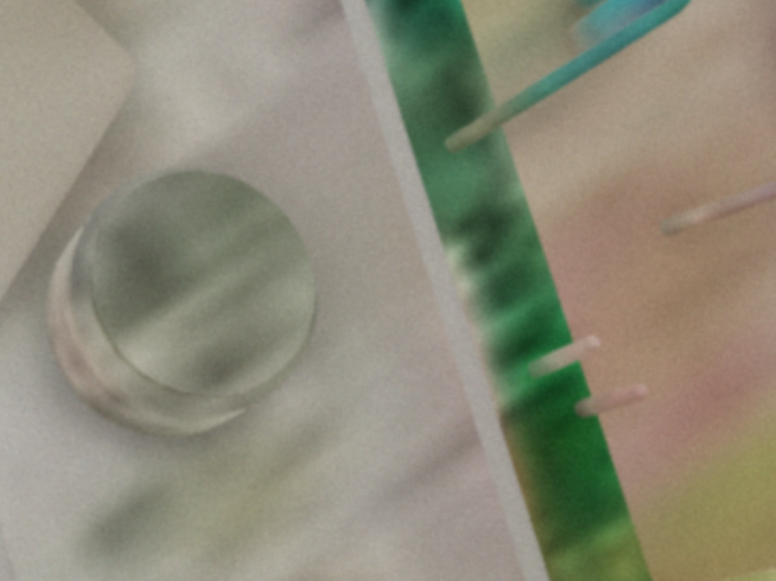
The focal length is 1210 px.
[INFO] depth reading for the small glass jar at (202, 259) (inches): 10.0
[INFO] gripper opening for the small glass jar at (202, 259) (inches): 2.4
